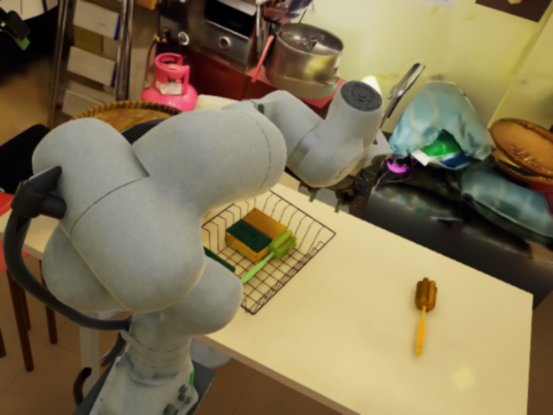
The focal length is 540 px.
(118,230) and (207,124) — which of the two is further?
(207,124)

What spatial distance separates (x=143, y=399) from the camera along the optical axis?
0.972 m

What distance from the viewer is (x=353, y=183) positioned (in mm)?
1055

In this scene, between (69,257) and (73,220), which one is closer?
(73,220)

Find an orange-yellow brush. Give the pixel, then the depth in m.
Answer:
[424, 290], 1.399 m

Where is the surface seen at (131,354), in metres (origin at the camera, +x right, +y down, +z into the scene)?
(-0.264, 0.268, 0.986)

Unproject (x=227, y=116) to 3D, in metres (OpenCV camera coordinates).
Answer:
(-0.053, -0.099, 0.585)

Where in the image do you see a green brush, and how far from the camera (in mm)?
(287, 243), 1418 mm

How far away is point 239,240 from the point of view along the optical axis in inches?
55.20

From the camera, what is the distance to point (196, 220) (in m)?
0.557

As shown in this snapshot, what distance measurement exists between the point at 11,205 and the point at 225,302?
376mm

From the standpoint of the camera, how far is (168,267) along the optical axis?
509mm

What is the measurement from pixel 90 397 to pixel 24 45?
2.469 ft

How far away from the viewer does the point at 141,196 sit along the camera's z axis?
52.7 cm

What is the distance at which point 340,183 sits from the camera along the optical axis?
3.307 ft

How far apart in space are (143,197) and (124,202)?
1.8 cm

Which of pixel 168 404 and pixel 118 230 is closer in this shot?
pixel 118 230

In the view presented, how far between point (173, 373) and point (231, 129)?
0.596 metres

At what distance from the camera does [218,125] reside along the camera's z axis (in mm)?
559
